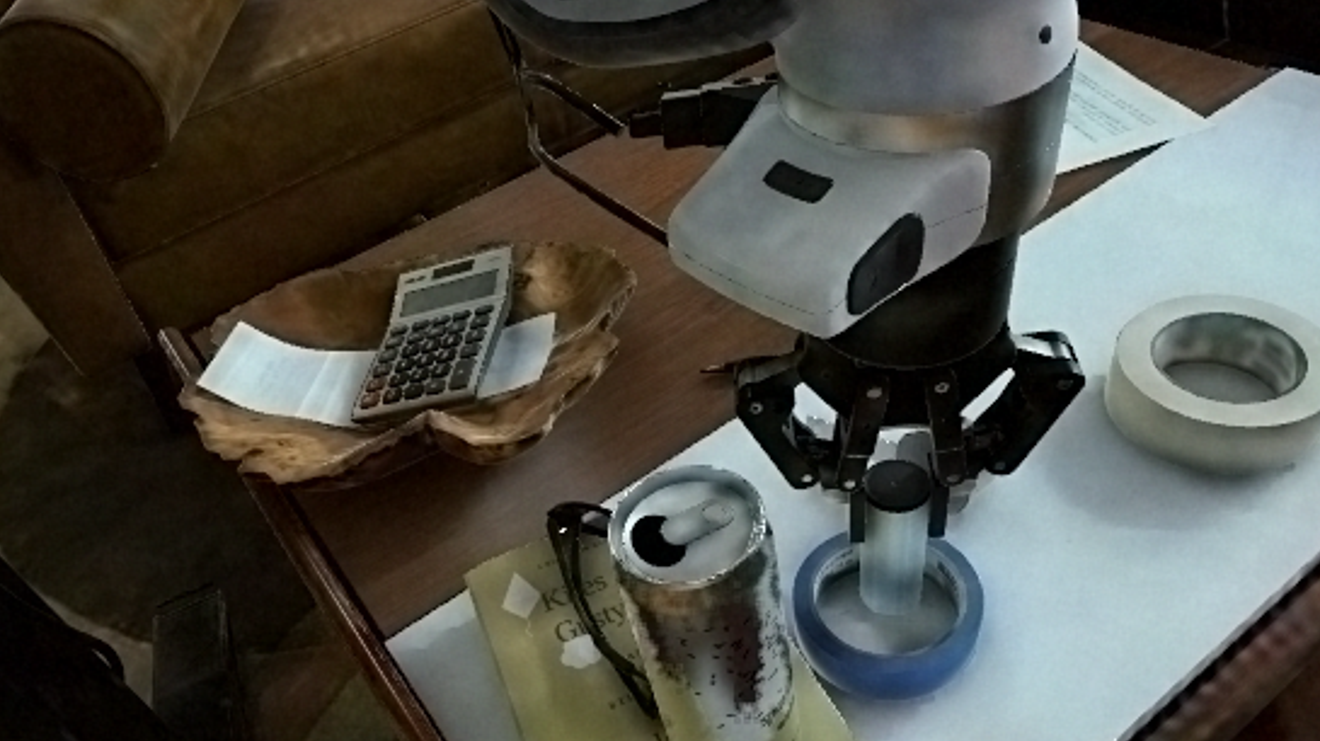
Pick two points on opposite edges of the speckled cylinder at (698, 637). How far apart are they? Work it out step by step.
Physical span ≈ 5.4 cm
Opposite edges: (642, 656), (784, 608)
Span in the image = √((784 − 642)² + (656 − 608)²) = 150 px
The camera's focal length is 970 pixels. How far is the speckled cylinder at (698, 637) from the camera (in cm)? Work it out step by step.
Distance = focal length × physical span / span in the image = 970 × 5.4 / 150 = 34.9 cm
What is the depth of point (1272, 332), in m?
0.566
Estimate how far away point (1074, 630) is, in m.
0.492
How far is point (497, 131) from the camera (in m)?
1.388
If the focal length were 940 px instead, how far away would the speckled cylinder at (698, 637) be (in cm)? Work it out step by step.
Distance = focal length × physical span / span in the image = 940 × 5.4 / 150 = 33.8 cm
